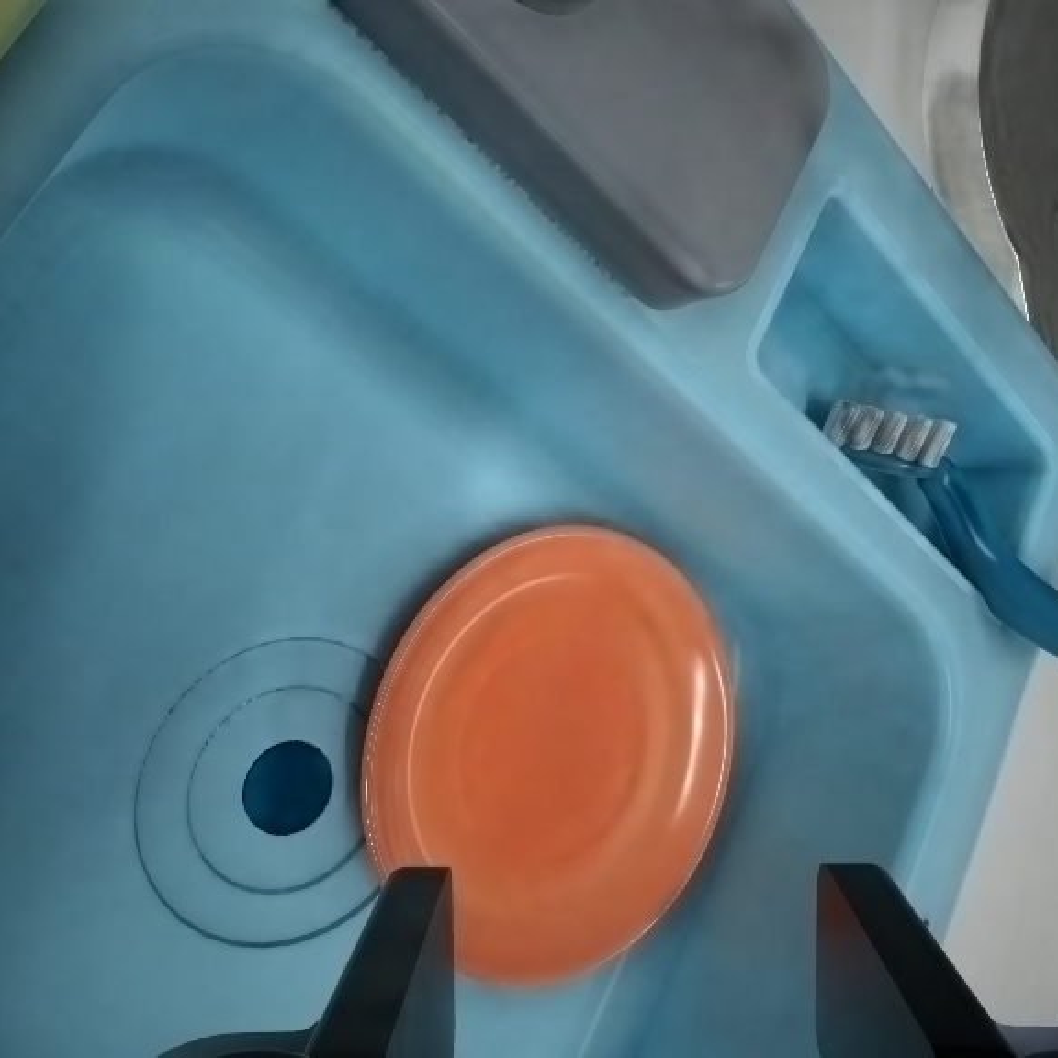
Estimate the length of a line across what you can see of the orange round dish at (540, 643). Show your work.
True span ≈ 9.7 cm
Edge pixels: (473, 978), (621, 533)
Span in the image = √((621 - 473)² + (978 - 533)²) = 469 px
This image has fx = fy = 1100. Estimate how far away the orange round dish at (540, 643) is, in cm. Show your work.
Depth = focal length · true span / span in the image = 1100 · 9.7 / 469 = 22.8 cm
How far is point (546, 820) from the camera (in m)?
0.239
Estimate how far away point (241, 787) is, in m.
0.205
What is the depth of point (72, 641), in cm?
18.3
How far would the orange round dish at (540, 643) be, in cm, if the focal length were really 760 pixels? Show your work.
Depth = focal length · true span / span in the image = 760 · 9.7 / 469 = 15.7 cm
